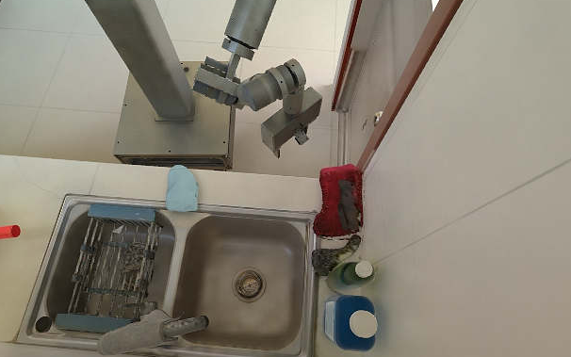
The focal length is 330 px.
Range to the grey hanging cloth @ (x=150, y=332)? 21.5 inches
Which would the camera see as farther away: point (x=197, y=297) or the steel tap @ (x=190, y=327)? point (x=197, y=297)
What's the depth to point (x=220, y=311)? 40.8 inches
